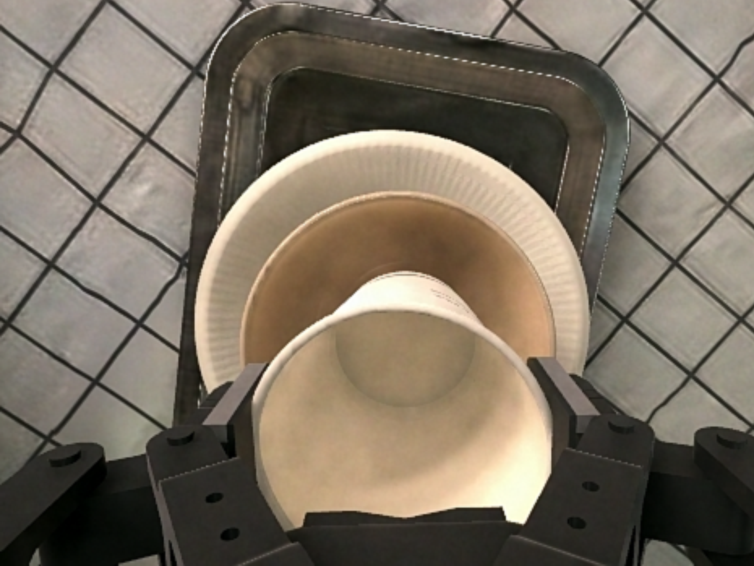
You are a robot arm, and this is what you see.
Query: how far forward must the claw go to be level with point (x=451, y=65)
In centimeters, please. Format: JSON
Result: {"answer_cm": 10.0}
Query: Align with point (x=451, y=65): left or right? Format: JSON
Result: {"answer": "right"}
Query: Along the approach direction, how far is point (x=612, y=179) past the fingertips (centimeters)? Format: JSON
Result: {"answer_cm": 9.8}
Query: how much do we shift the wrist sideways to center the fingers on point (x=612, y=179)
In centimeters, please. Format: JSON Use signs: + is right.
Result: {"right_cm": 9.5}
